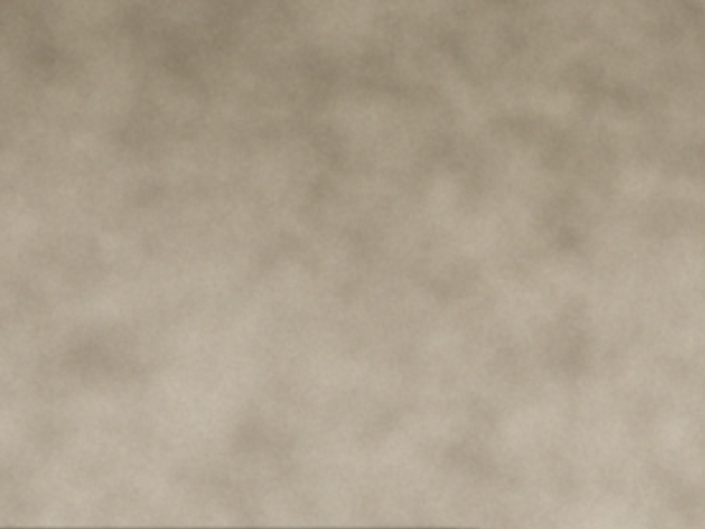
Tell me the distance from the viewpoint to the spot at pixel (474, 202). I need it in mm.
Close to 873 mm.
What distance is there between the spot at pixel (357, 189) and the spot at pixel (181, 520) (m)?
Best guess: 0.187 m.
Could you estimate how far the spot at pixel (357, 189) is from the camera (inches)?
It's about 34.2 in away.
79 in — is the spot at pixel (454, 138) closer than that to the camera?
Yes
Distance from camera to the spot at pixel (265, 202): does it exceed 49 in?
No
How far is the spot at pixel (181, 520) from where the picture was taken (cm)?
80.2 cm.
